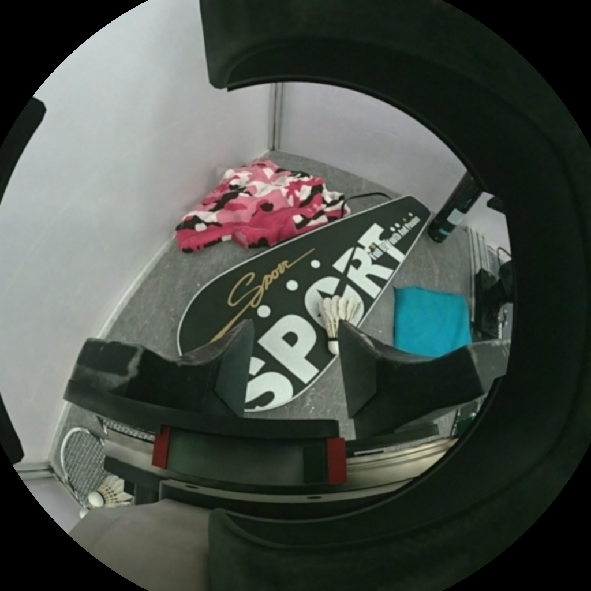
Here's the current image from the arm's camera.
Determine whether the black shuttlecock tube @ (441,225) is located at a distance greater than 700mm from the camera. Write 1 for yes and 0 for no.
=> 0
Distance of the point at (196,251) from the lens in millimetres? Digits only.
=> 452
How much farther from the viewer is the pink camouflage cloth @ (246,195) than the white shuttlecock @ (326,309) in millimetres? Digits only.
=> 158
